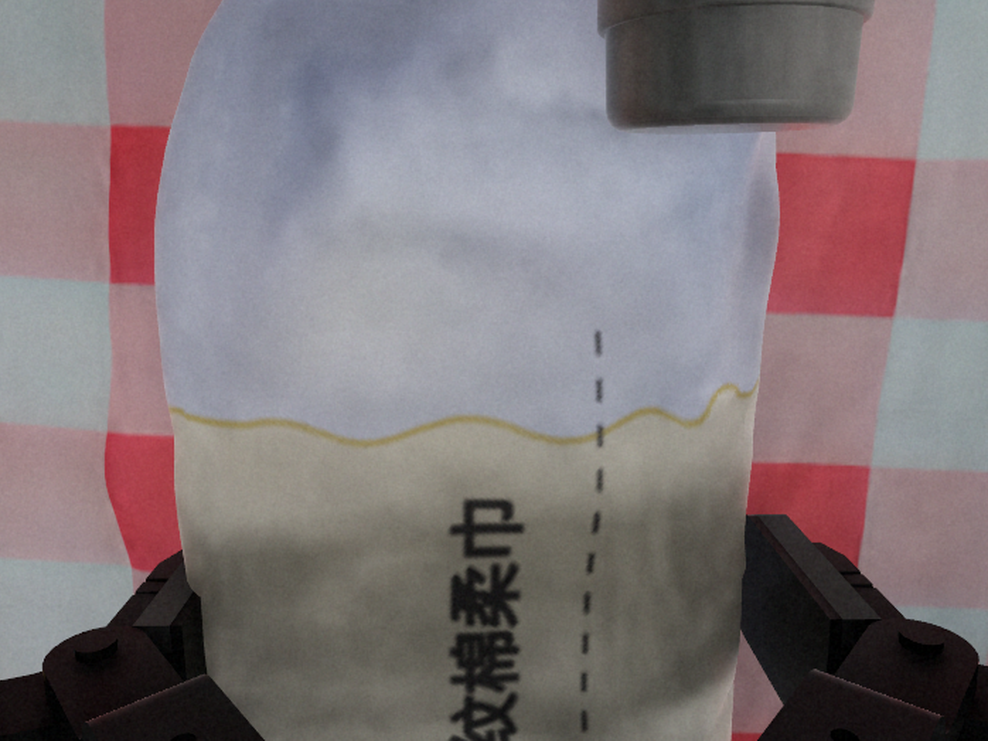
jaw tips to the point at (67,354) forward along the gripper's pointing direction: 7.1 centimeters
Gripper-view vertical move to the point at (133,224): up
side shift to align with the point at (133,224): left: 9.3 centimeters
